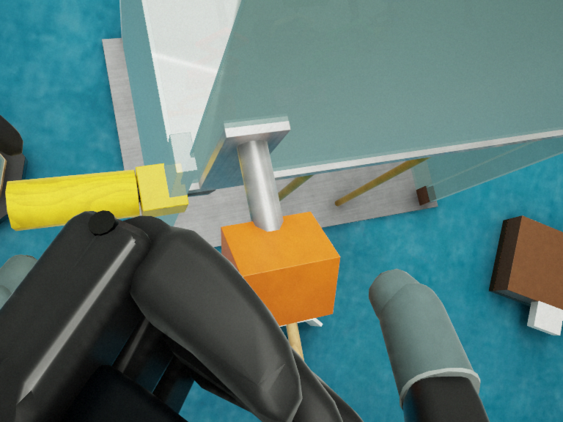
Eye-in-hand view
- farther-by pixel column 478, row 372 vs pixel column 210, row 322: 17.3 inches
- pixel column 478, row 372 distance from pixel column 516, row 379: 1.7 inches
- depth diff pixel column 421, row 206 - pixel column 311, row 395: 17.4 inches
- pixel column 276, row 176 distance to camera: 9.9 inches
